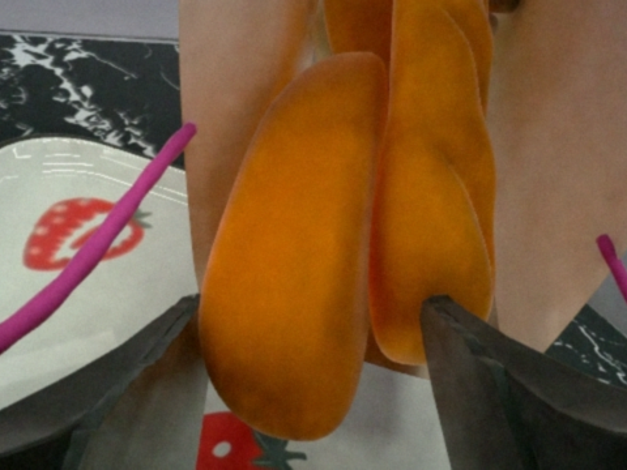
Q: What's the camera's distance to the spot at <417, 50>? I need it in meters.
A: The spot at <417, 50> sits about 0.19 meters away.
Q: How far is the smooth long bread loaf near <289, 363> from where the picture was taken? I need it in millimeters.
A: About 109 millimeters.
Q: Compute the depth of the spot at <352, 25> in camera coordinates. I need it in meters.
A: I'd say 0.27 meters.
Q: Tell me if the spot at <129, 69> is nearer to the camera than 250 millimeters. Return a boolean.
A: false
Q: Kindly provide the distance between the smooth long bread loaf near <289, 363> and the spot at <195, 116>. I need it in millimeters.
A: approx 74 millimeters
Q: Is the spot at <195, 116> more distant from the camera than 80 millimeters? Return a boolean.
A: true
